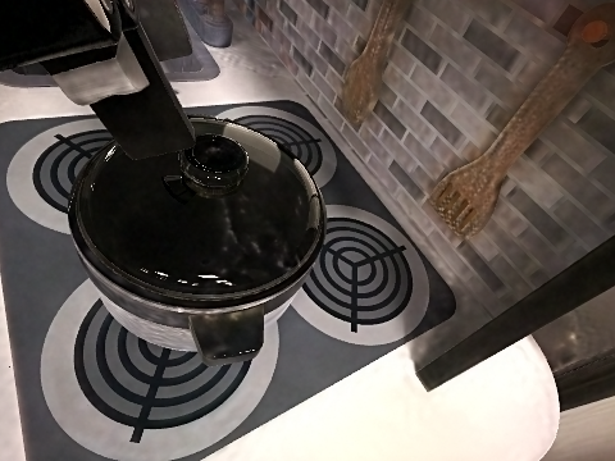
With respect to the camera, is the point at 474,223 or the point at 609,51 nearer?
the point at 609,51

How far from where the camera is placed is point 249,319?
157mm

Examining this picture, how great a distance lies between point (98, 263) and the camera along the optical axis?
14.9cm

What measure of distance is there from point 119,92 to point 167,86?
0.017m

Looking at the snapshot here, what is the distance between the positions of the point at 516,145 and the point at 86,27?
218mm

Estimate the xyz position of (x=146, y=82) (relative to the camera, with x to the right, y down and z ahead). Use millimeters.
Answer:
(-43, -40, 100)

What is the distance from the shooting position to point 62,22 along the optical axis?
63 millimetres

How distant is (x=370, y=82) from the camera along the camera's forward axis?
295mm

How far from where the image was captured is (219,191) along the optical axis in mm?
167

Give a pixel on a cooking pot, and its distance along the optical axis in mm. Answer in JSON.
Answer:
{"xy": [214, 333], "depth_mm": 150}

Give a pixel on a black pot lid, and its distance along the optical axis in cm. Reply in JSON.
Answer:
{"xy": [263, 231], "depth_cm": 16.4}

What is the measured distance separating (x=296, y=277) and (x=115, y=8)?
121mm

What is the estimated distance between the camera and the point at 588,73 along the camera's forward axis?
0.174 meters

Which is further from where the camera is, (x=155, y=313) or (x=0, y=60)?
(x=155, y=313)

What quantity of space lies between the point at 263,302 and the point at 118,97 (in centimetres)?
9.7

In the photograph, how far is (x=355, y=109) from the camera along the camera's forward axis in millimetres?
323

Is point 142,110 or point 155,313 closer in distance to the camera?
point 142,110

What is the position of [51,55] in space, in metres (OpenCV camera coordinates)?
(-0.047, -0.032, 0.069)

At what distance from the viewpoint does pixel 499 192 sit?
233 millimetres
